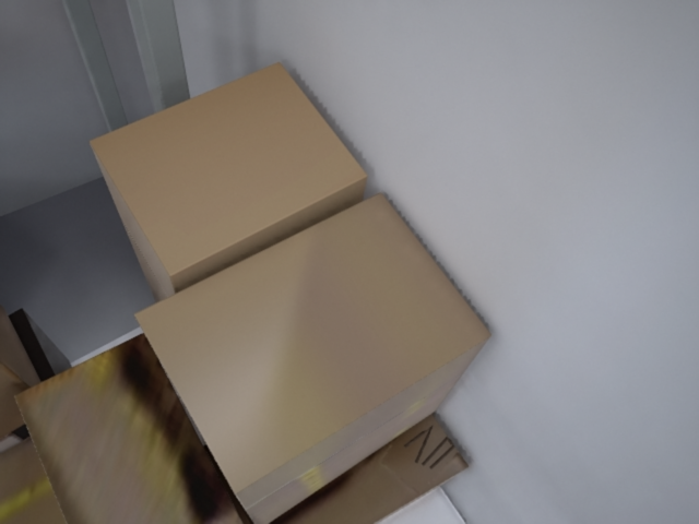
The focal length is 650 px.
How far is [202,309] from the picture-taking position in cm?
65.3

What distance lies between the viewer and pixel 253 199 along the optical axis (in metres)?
0.694

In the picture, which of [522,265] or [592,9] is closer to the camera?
[592,9]

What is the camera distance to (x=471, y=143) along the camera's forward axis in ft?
1.817

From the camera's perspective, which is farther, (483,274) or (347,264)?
(347,264)

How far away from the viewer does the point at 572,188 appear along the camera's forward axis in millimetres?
472

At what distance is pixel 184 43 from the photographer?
1157 millimetres

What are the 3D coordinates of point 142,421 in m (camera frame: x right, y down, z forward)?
(-0.233, 0.180, 0.736)

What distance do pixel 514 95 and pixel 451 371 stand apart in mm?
336

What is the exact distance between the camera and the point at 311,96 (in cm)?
79.2

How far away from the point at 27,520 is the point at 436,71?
74.5 centimetres

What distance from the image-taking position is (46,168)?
1645 millimetres

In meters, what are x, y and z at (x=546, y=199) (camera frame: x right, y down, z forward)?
(0.152, -0.048, 0.503)

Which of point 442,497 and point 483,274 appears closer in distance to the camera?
point 483,274

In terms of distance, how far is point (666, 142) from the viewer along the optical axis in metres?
0.384

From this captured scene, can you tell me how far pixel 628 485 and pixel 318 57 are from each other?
535 mm

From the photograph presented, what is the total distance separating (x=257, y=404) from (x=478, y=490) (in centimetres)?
47.4

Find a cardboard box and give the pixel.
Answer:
(320,342)
